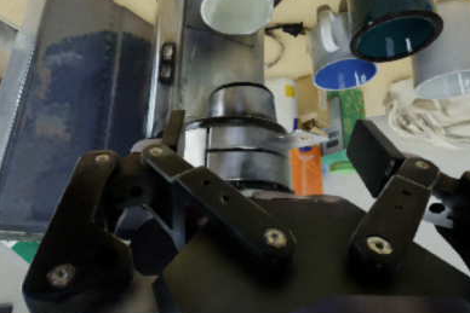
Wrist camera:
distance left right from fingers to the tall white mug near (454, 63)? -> right: 11.3 in
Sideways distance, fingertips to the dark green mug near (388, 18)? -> right: 6.8 in
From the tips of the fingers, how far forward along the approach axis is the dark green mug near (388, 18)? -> 9.4 in
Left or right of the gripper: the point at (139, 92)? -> left
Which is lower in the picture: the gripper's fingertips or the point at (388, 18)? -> the gripper's fingertips
